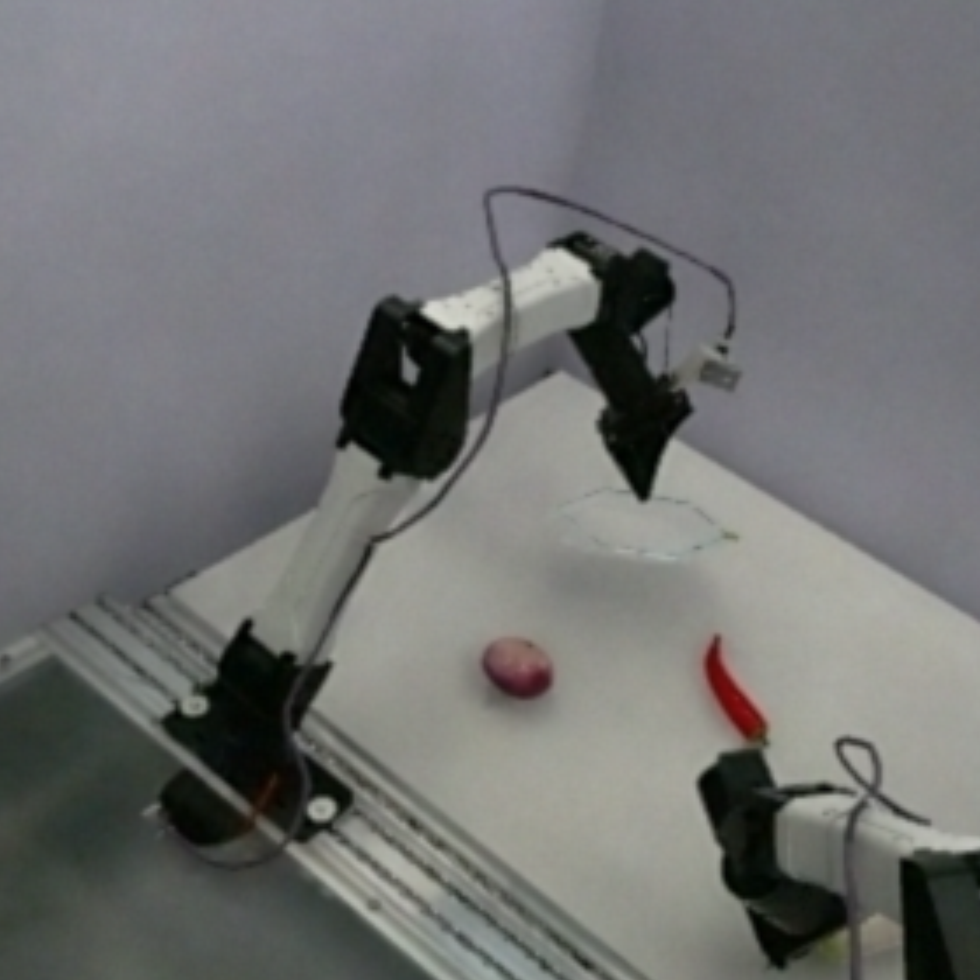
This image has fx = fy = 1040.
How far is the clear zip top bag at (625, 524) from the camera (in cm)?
125.8
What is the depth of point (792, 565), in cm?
140.4
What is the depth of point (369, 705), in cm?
109.9
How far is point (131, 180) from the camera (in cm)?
90.1
